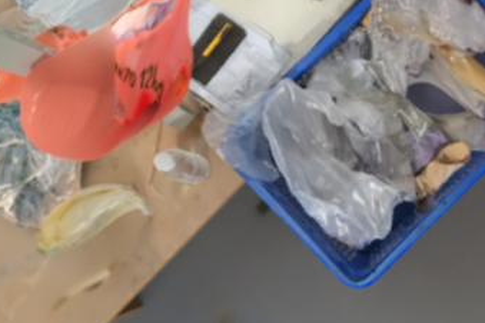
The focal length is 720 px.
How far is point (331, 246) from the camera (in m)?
1.46
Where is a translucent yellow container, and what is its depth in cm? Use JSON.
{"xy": [99, 210], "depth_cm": 132.9}
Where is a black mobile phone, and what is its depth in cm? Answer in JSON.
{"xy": [228, 43], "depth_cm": 151.6}
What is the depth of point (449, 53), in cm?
142.4
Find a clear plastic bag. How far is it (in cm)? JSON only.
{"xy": [239, 147], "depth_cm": 140.4}
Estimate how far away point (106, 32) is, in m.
0.92
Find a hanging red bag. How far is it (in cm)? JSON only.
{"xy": [132, 96], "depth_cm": 93.1}
